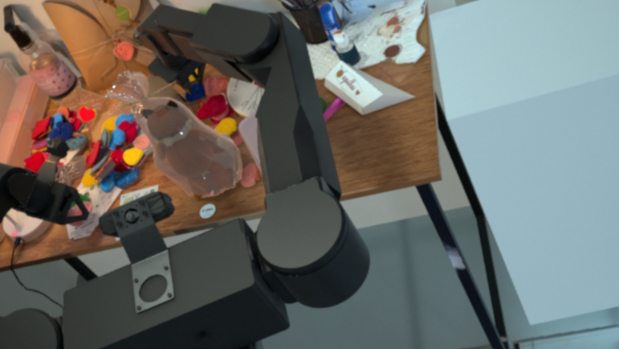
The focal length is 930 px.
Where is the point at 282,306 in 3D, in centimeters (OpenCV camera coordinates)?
(-3.5, 17.1, 121.6)

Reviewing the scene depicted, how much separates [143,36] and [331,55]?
34.5 centimetres

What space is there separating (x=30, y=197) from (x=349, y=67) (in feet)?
1.920

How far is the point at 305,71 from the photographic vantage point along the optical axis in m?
1.366

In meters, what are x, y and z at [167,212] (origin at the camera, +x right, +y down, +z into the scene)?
(-0.185, 0.050, 1.221)

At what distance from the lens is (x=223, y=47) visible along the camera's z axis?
4.623ft

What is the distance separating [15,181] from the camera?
4.970ft

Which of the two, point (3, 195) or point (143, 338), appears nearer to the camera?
point (143, 338)

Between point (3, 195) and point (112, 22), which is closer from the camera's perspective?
point (3, 195)

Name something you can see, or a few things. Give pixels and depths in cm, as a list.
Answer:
- translucent plastic bag (190, 153): 154.3 cm
- white textured mat (409, 11): 172.2 cm
- white box (368, 96): 160.1 cm

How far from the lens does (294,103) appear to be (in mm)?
1291

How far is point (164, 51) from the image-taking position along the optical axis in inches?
65.53

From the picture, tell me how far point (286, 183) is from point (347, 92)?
433 mm

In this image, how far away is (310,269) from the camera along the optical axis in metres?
1.126

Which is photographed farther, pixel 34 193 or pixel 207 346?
pixel 34 193

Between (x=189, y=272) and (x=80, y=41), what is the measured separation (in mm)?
833

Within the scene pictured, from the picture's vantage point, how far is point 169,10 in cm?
159.2

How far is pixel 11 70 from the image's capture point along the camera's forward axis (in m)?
1.909
